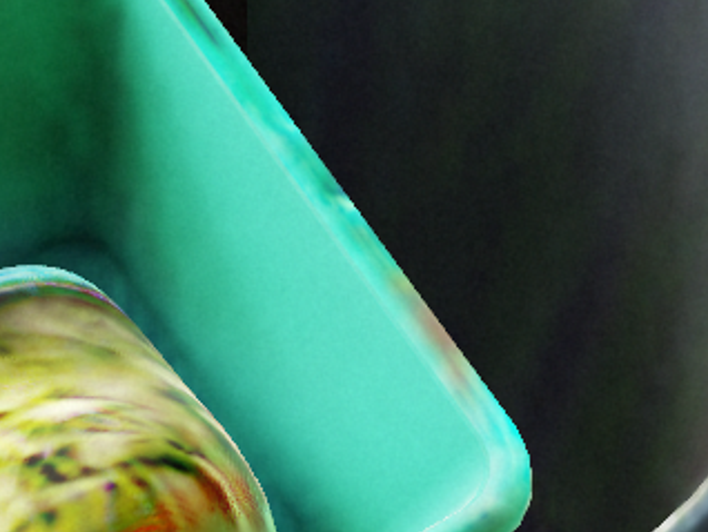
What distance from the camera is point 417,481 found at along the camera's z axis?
3.292ft

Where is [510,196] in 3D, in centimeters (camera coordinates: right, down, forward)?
(7.7, -3.4, 172.6)

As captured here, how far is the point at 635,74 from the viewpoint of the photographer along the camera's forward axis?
156.4 centimetres

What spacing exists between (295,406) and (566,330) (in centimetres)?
74.0

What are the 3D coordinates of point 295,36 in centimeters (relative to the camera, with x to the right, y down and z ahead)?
(-2.8, -10.8, 166.6)

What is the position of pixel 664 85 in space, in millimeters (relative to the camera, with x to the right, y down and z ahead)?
(136, -79, 1546)

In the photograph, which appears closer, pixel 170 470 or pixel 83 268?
pixel 170 470

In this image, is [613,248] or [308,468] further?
[613,248]

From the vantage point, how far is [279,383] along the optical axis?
3.453 feet

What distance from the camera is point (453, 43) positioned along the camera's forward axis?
1643 mm

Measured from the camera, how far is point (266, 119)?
1.009 metres

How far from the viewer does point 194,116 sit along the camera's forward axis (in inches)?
40.76

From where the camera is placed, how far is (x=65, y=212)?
43.72 inches

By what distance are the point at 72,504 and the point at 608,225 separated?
0.725m

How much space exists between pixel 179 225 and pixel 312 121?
2.180ft

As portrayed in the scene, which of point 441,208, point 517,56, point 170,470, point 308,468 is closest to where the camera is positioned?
point 170,470

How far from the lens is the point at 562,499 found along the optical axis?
1903mm

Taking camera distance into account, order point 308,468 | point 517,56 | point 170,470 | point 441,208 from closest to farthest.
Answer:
point 170,470
point 308,468
point 517,56
point 441,208

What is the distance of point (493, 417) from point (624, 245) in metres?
0.707

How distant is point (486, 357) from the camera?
1.867 metres

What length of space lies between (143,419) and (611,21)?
1.954 ft

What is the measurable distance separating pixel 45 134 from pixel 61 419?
11.3cm

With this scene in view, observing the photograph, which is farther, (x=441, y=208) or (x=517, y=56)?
(x=441, y=208)
